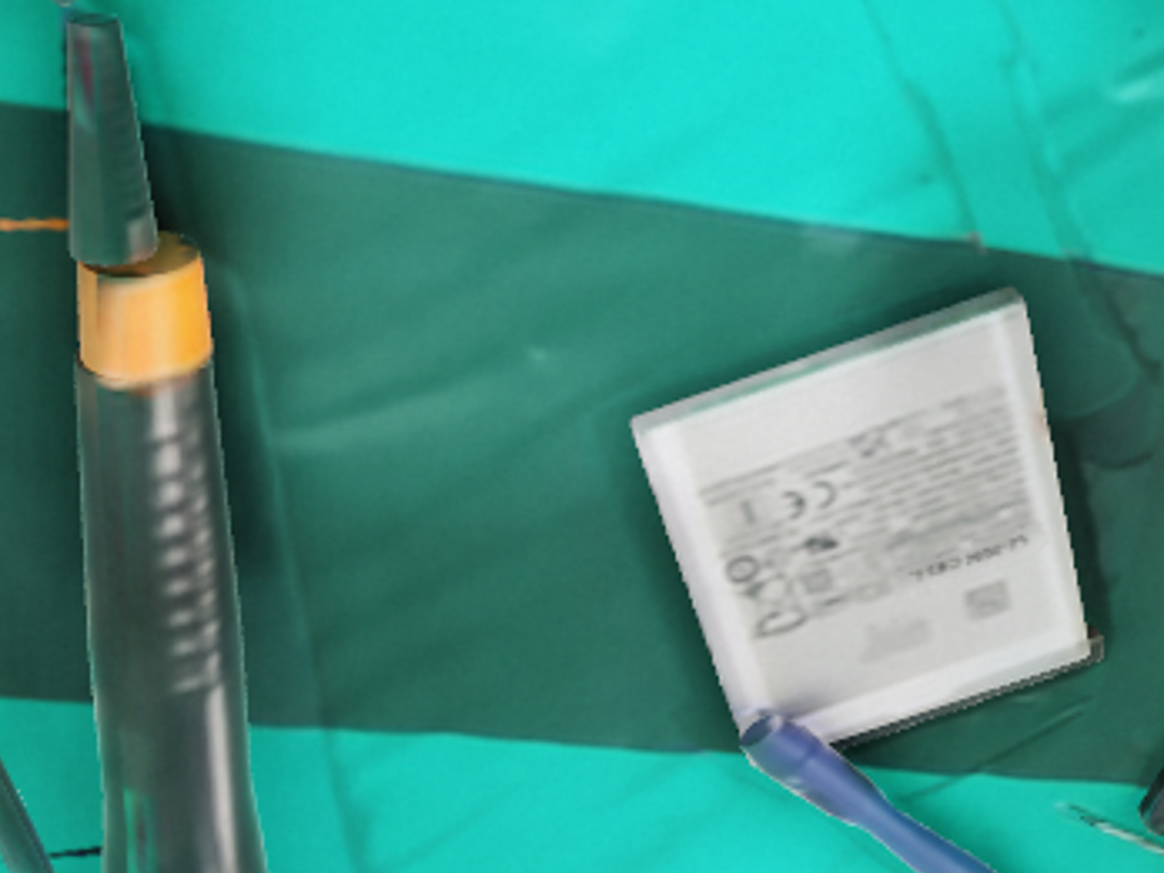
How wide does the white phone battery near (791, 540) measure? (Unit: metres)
Something like 0.052 m.

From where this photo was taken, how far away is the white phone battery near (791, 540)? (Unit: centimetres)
25.3 cm or so.

